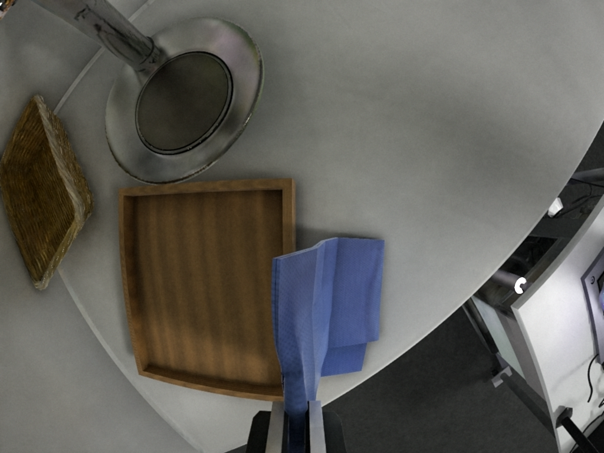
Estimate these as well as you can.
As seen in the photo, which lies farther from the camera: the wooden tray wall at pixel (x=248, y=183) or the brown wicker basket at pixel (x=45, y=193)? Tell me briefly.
The brown wicker basket, it's more distant.
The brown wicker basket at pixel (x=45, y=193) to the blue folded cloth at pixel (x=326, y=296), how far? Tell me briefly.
approx 43.9 centimetres
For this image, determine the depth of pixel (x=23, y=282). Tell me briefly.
Roughly 22.9 centimetres from the viewpoint.
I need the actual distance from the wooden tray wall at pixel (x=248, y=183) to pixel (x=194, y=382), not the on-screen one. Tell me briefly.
About 22.1 centimetres apart.
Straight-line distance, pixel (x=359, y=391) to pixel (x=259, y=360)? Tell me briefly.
117.6 centimetres or so.
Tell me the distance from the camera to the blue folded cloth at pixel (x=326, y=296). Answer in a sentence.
The blue folded cloth at pixel (x=326, y=296) sits about 20.7 centimetres away.
